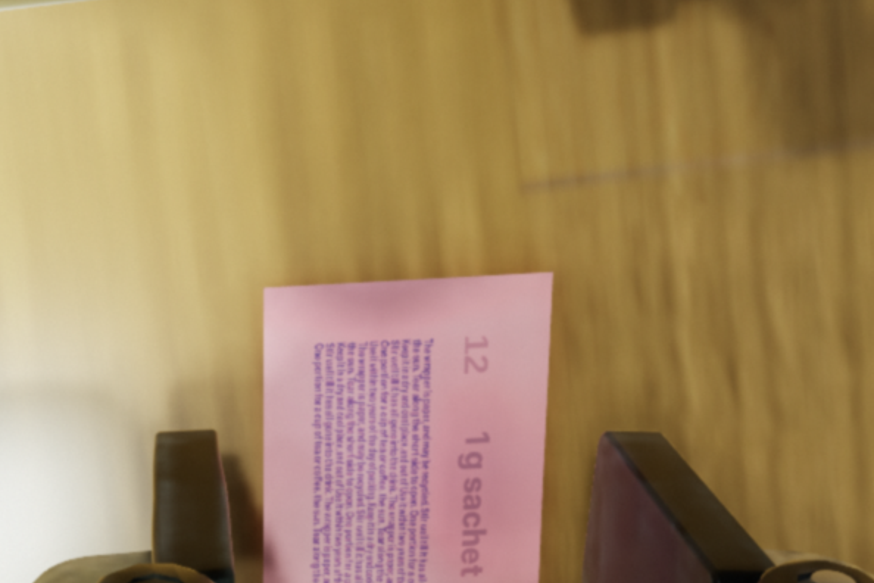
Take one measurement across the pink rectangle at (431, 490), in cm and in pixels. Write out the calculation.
Physical span: about 3.5 cm
Opposite edges: (263, 490), (542, 491)
Apparent span = sqrt((542 - 263)^2 + (491 - 490)^2) = 279 px
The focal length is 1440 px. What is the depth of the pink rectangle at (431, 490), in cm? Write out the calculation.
Distance from the camera = focal length * physical span / apparent span = 1440 * 3.5 / 279 = 18.1 cm
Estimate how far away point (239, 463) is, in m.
0.178
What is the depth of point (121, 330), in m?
0.174
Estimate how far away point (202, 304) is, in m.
0.174
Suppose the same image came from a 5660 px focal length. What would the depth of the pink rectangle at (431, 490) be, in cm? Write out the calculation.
Distance from the camera = focal length * physical span / apparent span = 5660 * 3.5 / 279 = 71.0 cm
